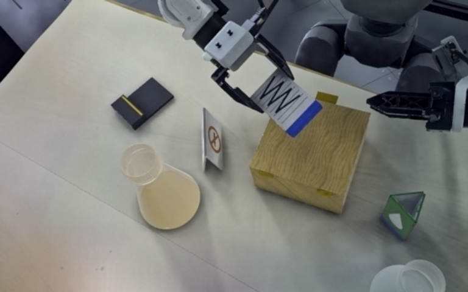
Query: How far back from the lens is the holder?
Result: about 803 mm
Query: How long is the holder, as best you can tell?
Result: about 102 mm
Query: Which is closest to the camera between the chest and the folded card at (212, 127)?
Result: the chest
